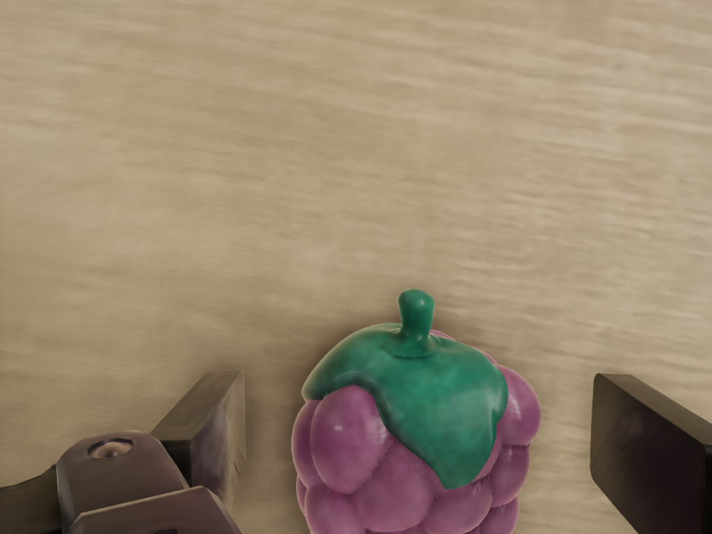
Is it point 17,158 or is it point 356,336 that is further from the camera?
point 17,158

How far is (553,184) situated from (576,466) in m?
0.069

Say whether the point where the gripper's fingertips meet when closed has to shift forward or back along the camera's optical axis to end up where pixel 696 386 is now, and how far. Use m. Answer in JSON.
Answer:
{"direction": "forward", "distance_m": 0.019}

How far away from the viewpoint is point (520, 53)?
132mm

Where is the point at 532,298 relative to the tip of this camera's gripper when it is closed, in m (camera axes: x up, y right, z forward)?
(0.022, 0.030, 0.017)

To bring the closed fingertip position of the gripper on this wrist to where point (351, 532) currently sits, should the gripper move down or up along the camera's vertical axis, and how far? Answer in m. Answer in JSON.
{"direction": "down", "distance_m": 0.018}

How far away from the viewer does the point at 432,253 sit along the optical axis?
0.448 feet

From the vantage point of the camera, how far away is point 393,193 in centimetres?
13.5

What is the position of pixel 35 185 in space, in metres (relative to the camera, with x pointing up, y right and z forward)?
(0.019, -0.075, 0.134)

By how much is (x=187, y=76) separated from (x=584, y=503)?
0.140 m

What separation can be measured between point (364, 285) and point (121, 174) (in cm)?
6.2

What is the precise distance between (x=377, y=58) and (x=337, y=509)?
9.6 cm

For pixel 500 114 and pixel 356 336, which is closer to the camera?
pixel 356 336

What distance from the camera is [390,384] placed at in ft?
0.327

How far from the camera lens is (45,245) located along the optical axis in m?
0.136

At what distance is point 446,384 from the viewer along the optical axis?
100mm

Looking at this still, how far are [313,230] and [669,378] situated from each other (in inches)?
3.68

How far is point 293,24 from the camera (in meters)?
0.131

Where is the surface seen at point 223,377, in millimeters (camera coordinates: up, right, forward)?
(-20, -24, 106)

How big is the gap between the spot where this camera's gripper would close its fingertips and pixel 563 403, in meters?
0.043

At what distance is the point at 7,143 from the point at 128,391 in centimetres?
6.4

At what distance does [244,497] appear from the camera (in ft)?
0.467

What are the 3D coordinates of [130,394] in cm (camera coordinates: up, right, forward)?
(-3.1, -5.4, 13.9)

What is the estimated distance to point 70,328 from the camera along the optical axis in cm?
13.8
